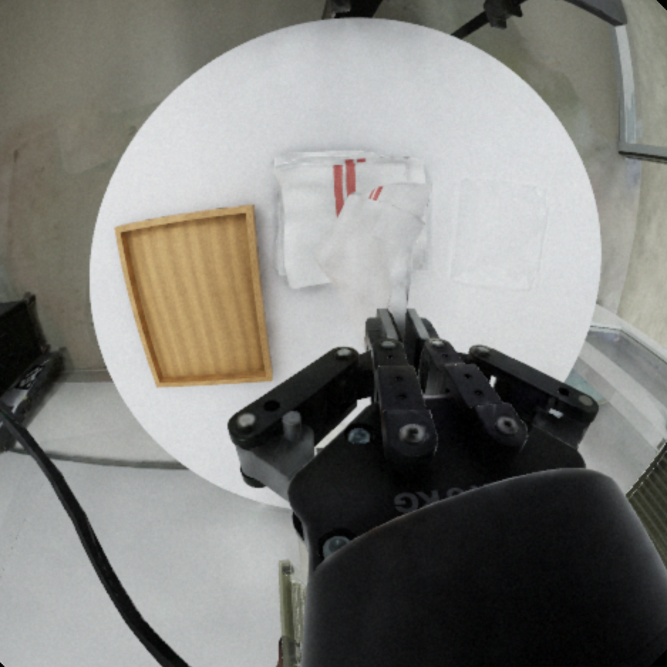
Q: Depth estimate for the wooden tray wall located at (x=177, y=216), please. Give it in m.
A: 0.327 m
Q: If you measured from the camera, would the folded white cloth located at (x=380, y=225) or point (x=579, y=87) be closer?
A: the folded white cloth located at (x=380, y=225)
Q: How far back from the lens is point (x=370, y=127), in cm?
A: 33.1 cm
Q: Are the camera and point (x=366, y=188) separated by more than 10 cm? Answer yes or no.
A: yes
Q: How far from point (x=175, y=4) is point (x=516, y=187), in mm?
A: 1285 mm
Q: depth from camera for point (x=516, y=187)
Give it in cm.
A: 38.3 cm
